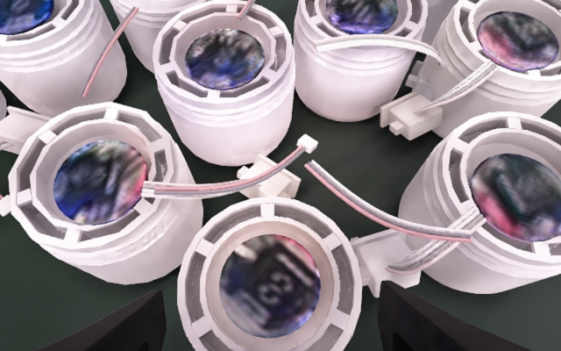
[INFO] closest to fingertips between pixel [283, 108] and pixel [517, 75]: Pixel [283, 108]
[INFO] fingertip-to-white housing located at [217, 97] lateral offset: 0.019 metres left
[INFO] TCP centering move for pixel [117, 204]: 0.046 metres left, then 0.027 metres up
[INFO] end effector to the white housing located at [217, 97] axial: 0.039 metres
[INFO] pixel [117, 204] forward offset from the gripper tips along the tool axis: 0.011 metres
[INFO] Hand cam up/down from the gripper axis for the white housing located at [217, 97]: Up
